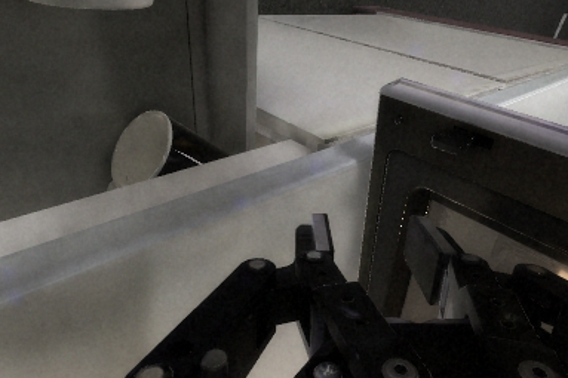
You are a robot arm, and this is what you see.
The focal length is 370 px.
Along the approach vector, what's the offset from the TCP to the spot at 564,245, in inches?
1.7 inches.

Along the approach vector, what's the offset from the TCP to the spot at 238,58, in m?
0.233 metres.

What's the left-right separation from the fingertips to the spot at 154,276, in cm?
11.3 centimetres to the left.

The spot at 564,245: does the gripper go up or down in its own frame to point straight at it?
Down.

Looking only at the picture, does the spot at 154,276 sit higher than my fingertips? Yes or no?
No.

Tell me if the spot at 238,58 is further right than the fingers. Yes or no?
No.

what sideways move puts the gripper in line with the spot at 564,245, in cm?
12.7 centimetres to the right.

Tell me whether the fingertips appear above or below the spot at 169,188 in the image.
Below.

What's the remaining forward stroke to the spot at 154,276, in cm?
3.5 centimetres.

